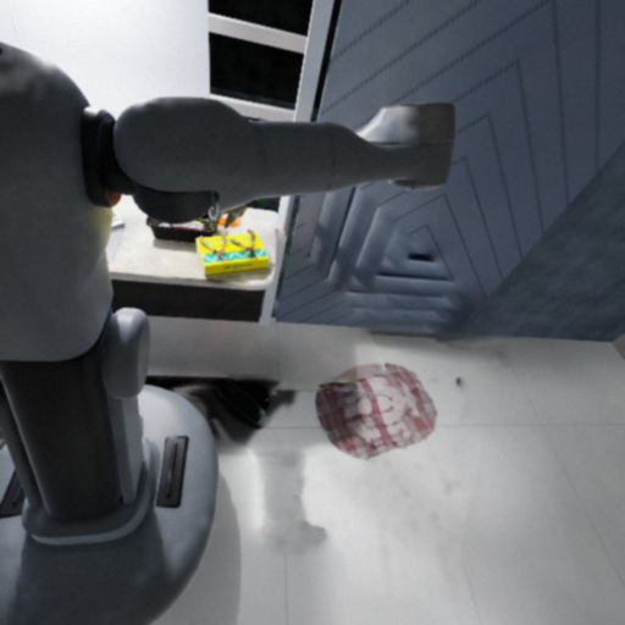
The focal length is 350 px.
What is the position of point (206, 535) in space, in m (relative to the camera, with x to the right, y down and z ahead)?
(-0.266, 0.561, 0.893)

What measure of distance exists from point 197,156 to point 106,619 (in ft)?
3.060

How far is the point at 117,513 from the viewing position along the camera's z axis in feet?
2.568

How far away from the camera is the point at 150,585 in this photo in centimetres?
78.3

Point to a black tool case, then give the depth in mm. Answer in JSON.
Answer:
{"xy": [189, 236], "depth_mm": 1042}

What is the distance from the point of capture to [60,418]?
0.617m

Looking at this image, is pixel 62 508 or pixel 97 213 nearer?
pixel 97 213

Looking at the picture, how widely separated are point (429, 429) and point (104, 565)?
1178 mm

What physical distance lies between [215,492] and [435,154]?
0.951m

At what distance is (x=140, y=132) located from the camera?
1.137 feet

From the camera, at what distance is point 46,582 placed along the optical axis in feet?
2.439

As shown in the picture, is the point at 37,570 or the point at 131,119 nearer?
the point at 131,119

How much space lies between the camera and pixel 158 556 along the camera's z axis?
813 millimetres

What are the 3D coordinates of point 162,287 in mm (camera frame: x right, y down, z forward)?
(-599, -100, 1421)

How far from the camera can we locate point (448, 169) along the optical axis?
50.9cm

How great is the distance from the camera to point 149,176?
361mm

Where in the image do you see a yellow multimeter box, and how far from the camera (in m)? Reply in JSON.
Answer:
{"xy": [232, 255], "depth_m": 1.009}

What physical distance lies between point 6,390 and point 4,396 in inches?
1.76

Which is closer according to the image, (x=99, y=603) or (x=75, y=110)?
(x=75, y=110)

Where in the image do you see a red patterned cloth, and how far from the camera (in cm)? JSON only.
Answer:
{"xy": [344, 405], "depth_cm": 145.4}
